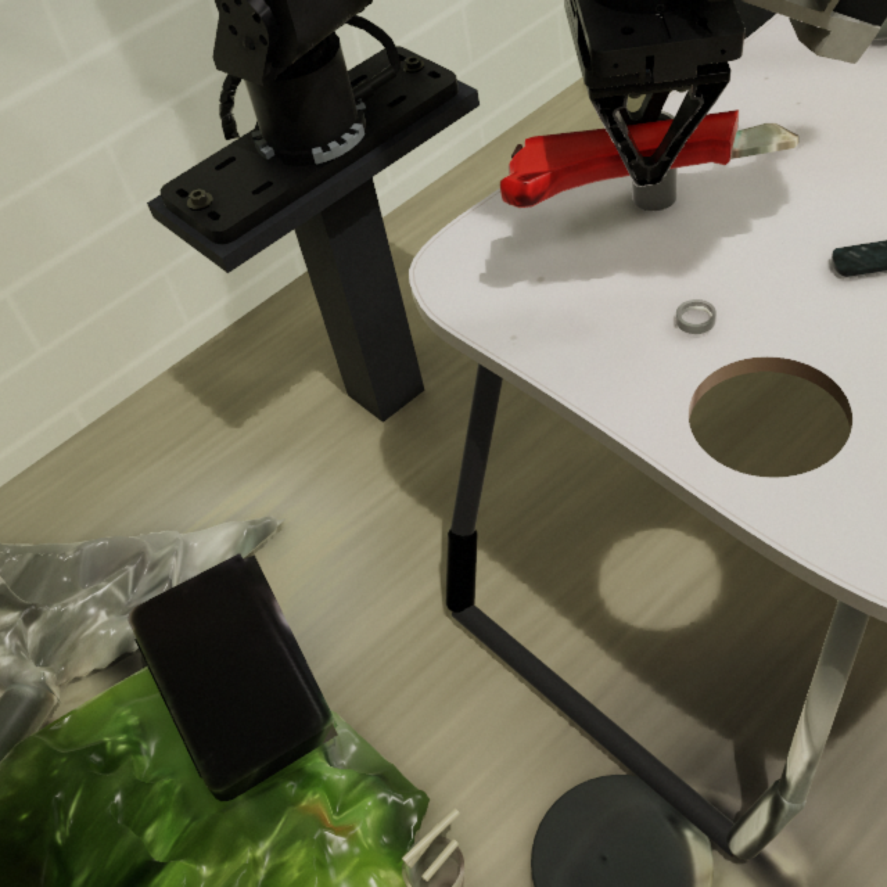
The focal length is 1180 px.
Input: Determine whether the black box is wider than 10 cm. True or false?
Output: False.
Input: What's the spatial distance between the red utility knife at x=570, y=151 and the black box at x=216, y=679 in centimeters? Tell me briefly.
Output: Approximately 38.5 cm.
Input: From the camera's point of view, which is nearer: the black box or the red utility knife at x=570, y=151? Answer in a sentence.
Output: The red utility knife is in front.
